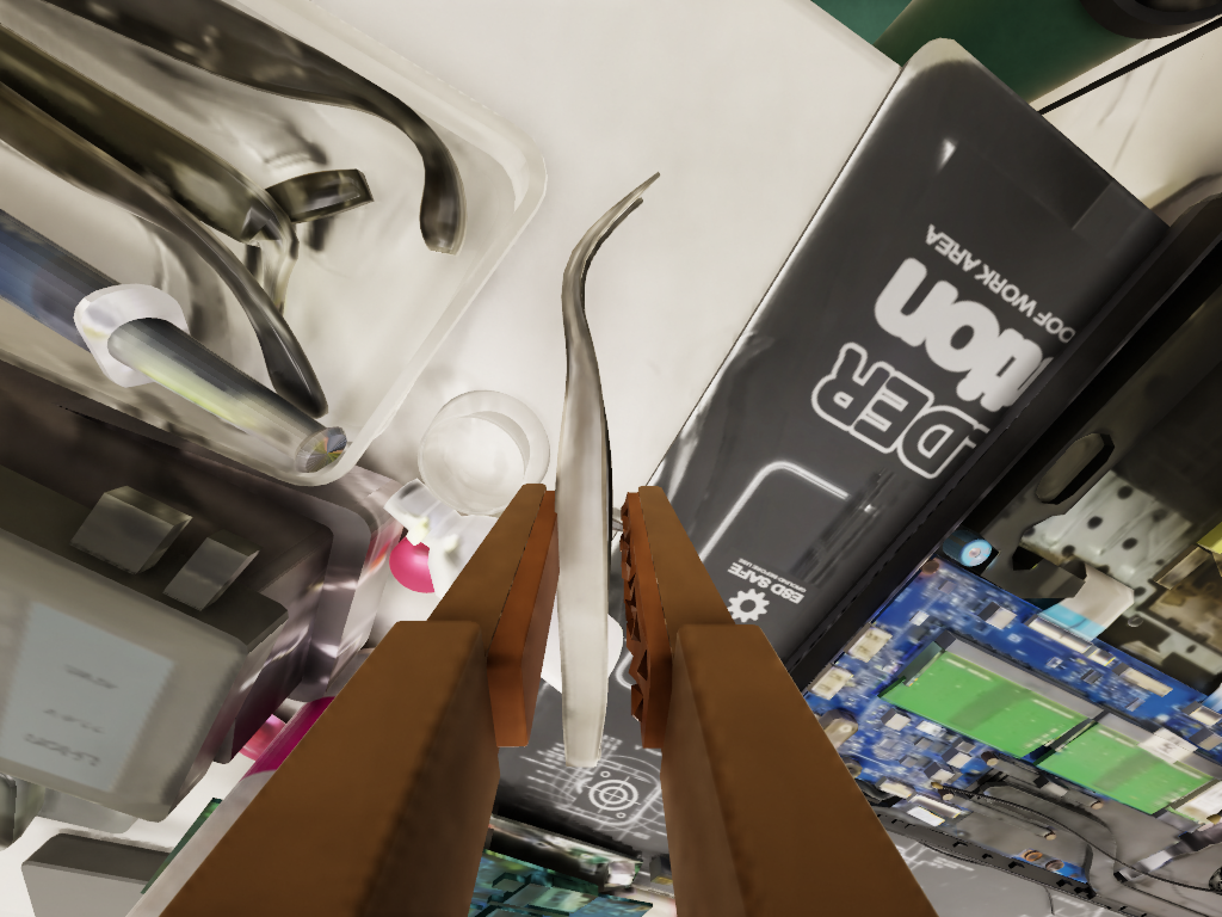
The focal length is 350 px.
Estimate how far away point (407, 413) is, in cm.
11.3
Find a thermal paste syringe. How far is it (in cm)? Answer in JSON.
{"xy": [50, 282], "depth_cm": 8.0}
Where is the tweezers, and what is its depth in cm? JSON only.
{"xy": [587, 705], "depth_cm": 7.7}
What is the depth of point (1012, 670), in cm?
12.3
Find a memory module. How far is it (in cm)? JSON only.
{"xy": [993, 714], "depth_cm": 13.2}
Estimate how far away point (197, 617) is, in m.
0.068
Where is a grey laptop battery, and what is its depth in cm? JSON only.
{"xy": [88, 650], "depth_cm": 7.0}
